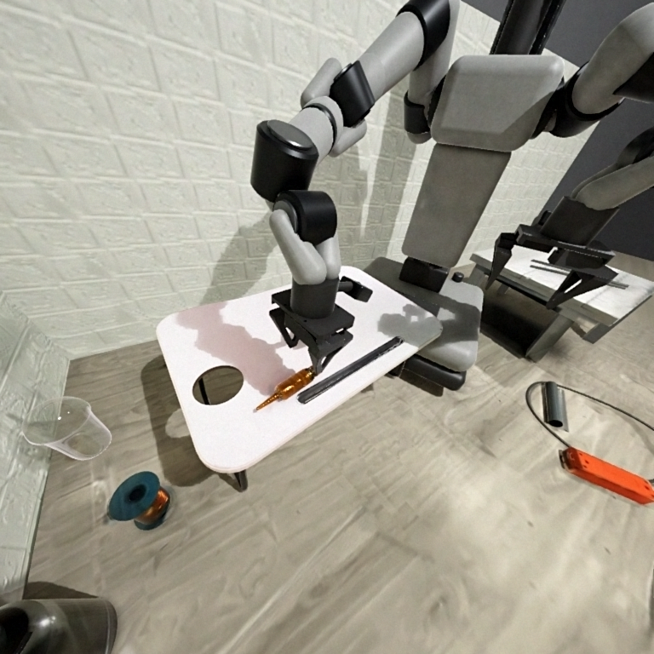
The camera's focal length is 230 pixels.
<question>From this vantage point, how far off is the point at (467,364)?</question>
<answer>0.626 metres.</answer>
<question>Compare the depth of the orange power strip @ (609,476) and the clear plastic cup @ (74,434). Which is farther?</question>
<answer>The orange power strip.</answer>
<question>What's the as-the-crow-flies distance from the bench @ (583,312) to the orange power strip @ (609,476)?</question>
<answer>0.448 metres.</answer>
<question>Check if the point at (426,124) is closer to camera than the bench @ (583,312).</question>
<answer>Yep.</answer>
<question>Between the clear plastic cup @ (74,434) and the point at (426,124), what's the distance?</question>
<answer>1.034 metres.</answer>
<question>how far is it the point at (423,95) to the point at (467,364)</question>
<answer>0.655 metres.</answer>
<question>I want the depth gap: how far behind the point at (423,95) is the point at (600,328)?</question>
<answer>0.479 metres.</answer>
<question>Depth of the point at (335,226) from the viewer?</question>
<answer>0.249 metres.</answer>
